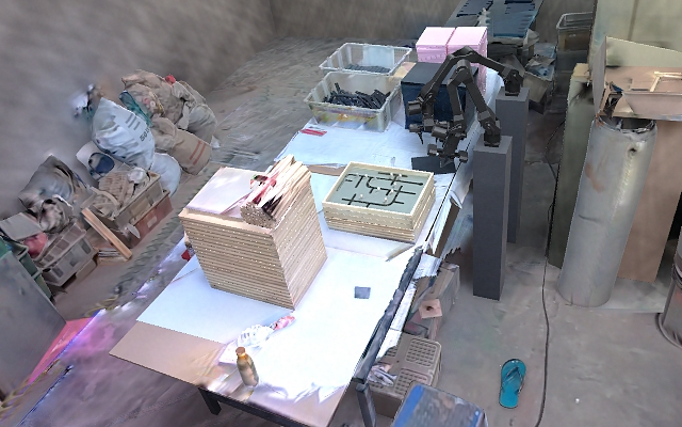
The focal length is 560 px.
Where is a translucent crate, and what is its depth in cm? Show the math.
Location: (321, 115)
Edges: (304, 98), (401, 104)
Span in pixels = sqrt((401 - 304)**2 + (104 - 98)**2) = 97 px
Real span ~ 54.6 cm
Distance = focal length * real span / span in pixels = 560 * 54.6 / 97 = 315.2 cm
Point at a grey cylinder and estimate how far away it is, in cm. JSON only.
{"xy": [605, 171], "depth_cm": 234.0}
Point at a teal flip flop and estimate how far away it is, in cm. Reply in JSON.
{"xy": [508, 384], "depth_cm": 254.9}
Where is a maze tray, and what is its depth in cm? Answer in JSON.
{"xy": [426, 176], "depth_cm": 241.1}
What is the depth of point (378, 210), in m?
2.261
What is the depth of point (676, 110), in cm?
215.2
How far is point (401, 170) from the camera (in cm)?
245.1
